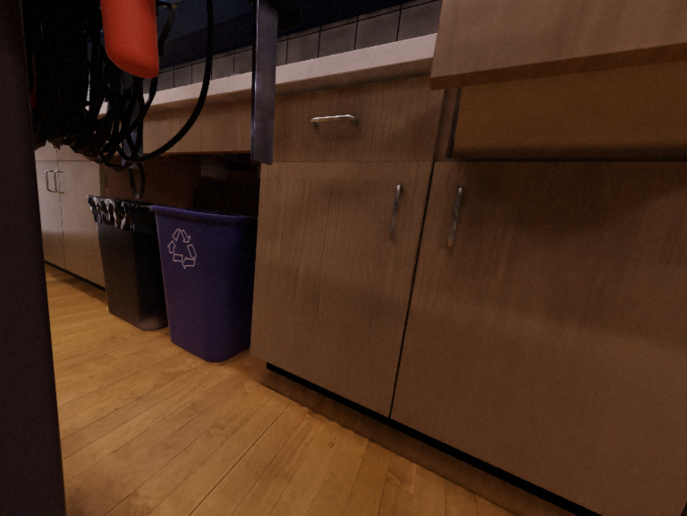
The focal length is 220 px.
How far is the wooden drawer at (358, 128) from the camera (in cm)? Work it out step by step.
True size: about 15.4 cm
Opposite edges: (358, 161), (359, 85)
Size in the image = sqrt((359 - 358)^2 + (161 - 85)^2) = 76 px
Distance from the camera = focal length * true size / size in the image = 220 * 15.4 / 76 = 44.6 cm
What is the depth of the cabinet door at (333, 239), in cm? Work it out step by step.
True size: about 55.9 cm
Opposite edges: (309, 381), (347, 161)
Size in the image = sqrt((347 - 309)^2 + (381 - 161)^2) = 223 px
Distance from the camera = focal length * true size / size in the image = 220 * 55.9 / 223 = 55.1 cm
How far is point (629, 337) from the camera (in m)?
0.33
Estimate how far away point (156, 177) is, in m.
1.13
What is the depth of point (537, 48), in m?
0.17
